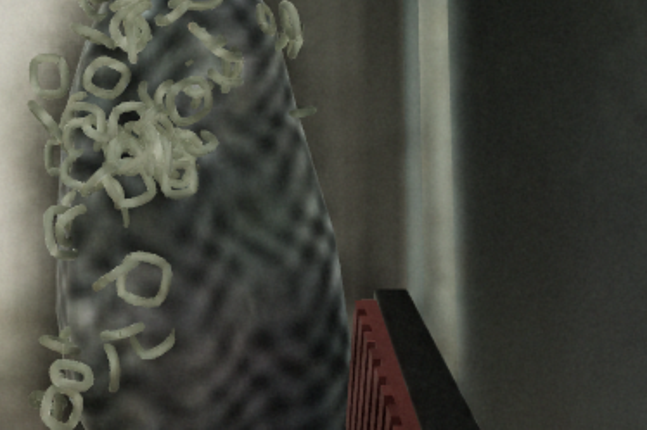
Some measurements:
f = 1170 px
Considering the dark grey scourer and the point at x=573, y=275, the one nearest the gripper tips turns out to be the dark grey scourer.
I need to move sideways to line up with the point at x=426, y=247, and the move is 2.1 inches right.
The approach-axis offset between the TCP and the point at x=426, y=247 is 2.1 inches.
